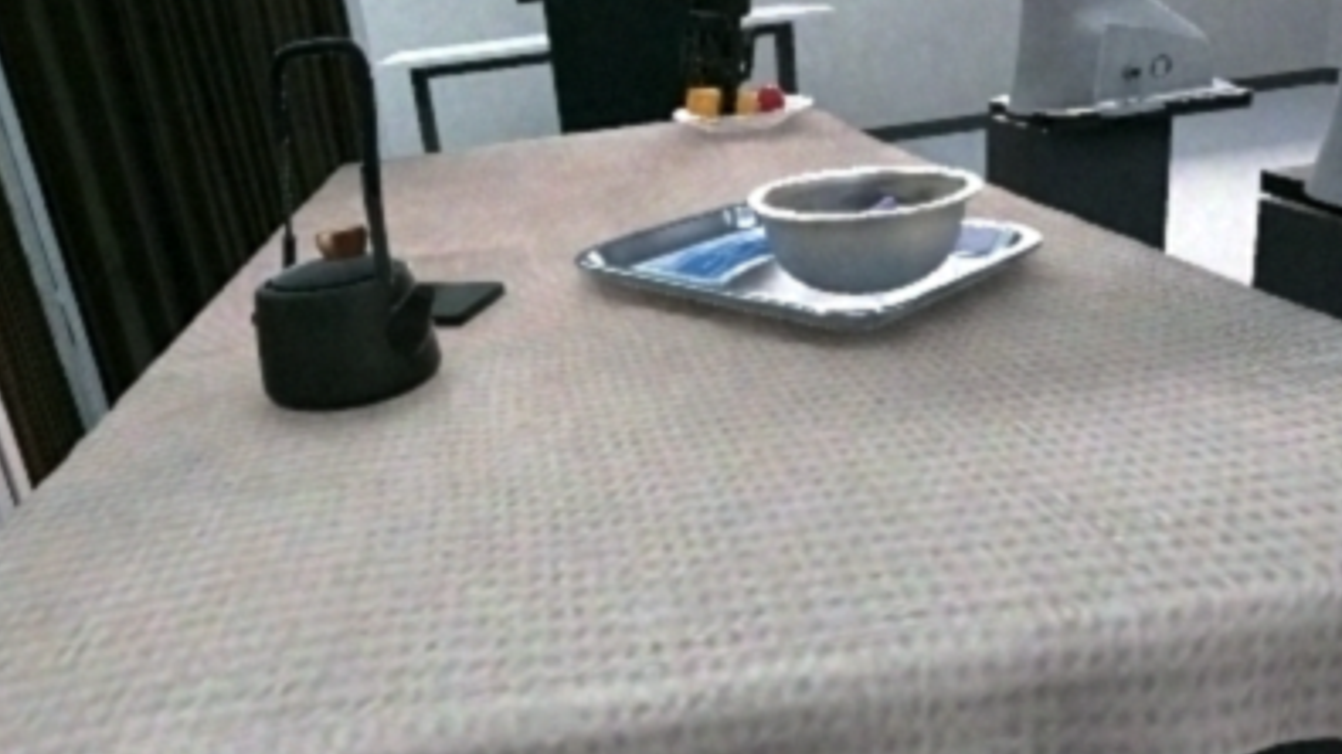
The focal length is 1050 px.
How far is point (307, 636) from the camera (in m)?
0.342
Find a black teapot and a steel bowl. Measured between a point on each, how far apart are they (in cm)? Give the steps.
Black teapot: pixel (389, 320), depth ≈ 52.6 cm
Steel bowl: pixel (810, 242), depth ≈ 58.3 cm
Offset across the image ≈ 22.5 cm
Depth offset = 58.3 - 52.6 = 5.7 cm
Distance = sqrt(offset across the image^2 + depth offset^2) = sqrt(22.5^2 + 5.7^2) = 23.2 cm
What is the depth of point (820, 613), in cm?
32.2
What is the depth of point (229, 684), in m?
0.322
